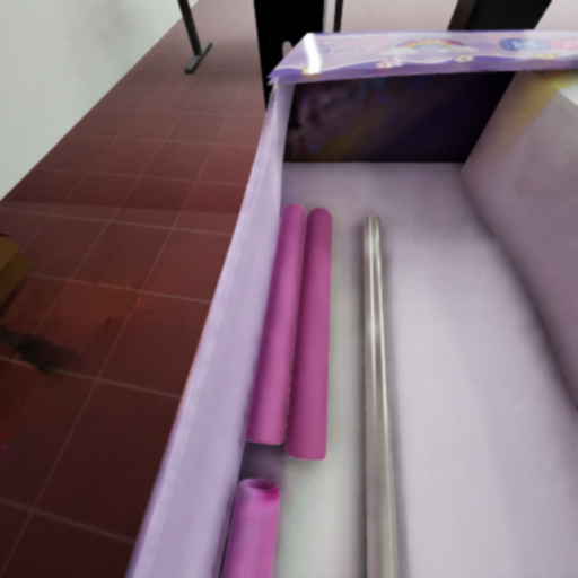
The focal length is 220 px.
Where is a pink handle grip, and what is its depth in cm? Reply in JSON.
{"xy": [311, 391], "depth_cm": 7.5}
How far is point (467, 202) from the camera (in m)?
0.126
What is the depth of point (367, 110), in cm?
12.6
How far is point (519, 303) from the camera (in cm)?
9.8
